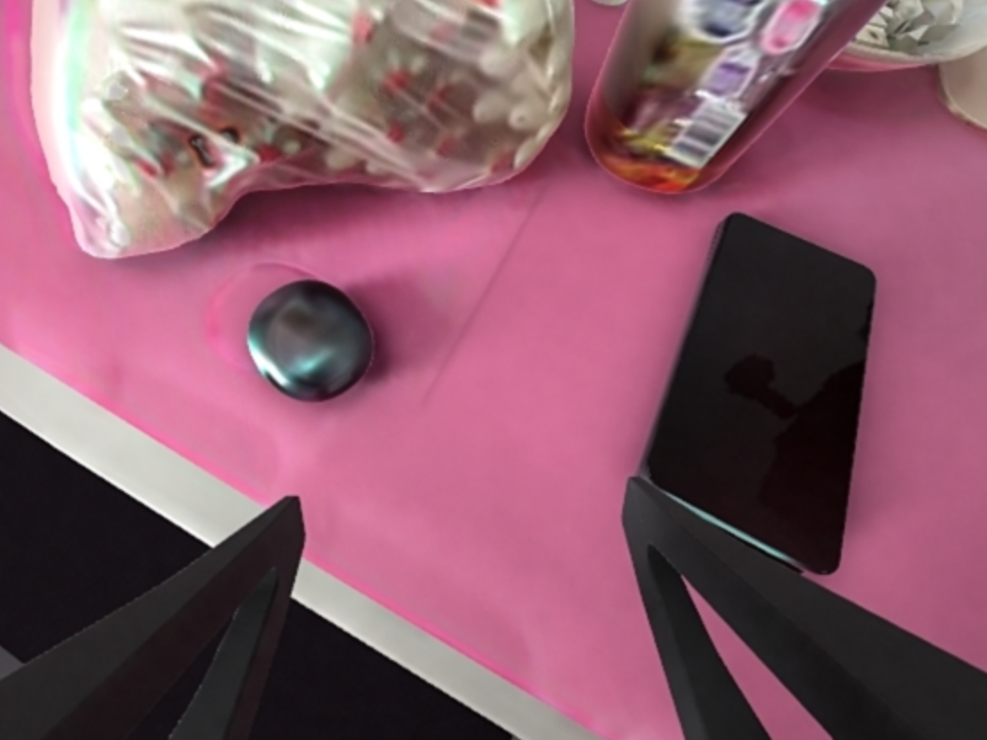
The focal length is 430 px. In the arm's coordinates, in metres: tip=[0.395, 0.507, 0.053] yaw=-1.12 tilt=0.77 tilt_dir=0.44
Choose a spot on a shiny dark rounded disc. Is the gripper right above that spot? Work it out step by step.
Shiny dark rounded disc: at (324, 358)
Spot straight below the gripper: (464, 503)
Error right in the image ~ -0.058 m
Error up in the image ~ 0.057 m
Image right, in the arm's axes = (cos(yaw), sin(yaw)) = (cos(-1.12), sin(-1.12)) = (0.436, -0.900)
Image up, in the arm's axes = (-sin(yaw), cos(yaw)) = (0.900, 0.436)
Move = error right * image right + error up * image up = -0.058 * (0.436, -0.900) + 0.057 * (0.900, 0.436) = (0.026, 0.077) m
Target = tip + move = (0.395, 0.507) + (0.026, 0.077) = (0.421, 0.584) m
Length of the move = sqrt(0.026**2 + 0.077**2) = 0.081 m
Lined up (within 0.02 m)? 0.081 >= 0.02, so no
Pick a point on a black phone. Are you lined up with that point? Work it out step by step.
Black phone: at (767, 422)
Spot straight below the gripper: (464, 503)
Error right in the image ~ 0.129 m
Error up in the image ~ 0.028 m
Image right, in the arm's axes = (cos(yaw), sin(yaw)) = (cos(-1.12), sin(-1.12)) = (0.436, -0.900)
Image up, in the arm's axes = (-sin(yaw), cos(yaw)) = (0.900, 0.436)
Move = error right * image right + error up * image up = 0.129 * (0.436, -0.900) + 0.028 * (0.900, 0.436) = (0.081, -0.104) m
Target = tip + move = (0.395, 0.507) + (0.081, -0.104) = (0.476, 0.403) m
Length of the move = sqrt(0.081**2 + (-0.104)**2) = 0.132 m
Lined up (within 0.02 m)? 0.132 >= 0.02, so no
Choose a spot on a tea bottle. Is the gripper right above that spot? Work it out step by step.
Tea bottle: at (712, 63)
Spot straight below the gripper: (464, 503)
Error right in the image ~ 0.098 m
Error up in the image ~ 0.158 m
Image right, in the arm's axes = (cos(yaw), sin(yaw)) = (cos(-1.12), sin(-1.12)) = (0.436, -0.900)
Image up, in the arm's axes = (-sin(yaw), cos(yaw)) = (0.900, 0.436)
Move = error right * image right + error up * image up = 0.098 * (0.436, -0.900) + 0.158 * (0.900, 0.436) = (0.185, -0.019) m
Target = tip + move = (0.395, 0.507) + (0.185, -0.019) = (0.580, 0.488) m
Length of the move = sqrt(0.185**2 + (-0.019)**2) = 0.186 m
Lined up (within 0.02 m)? 0.186 >= 0.02, so no
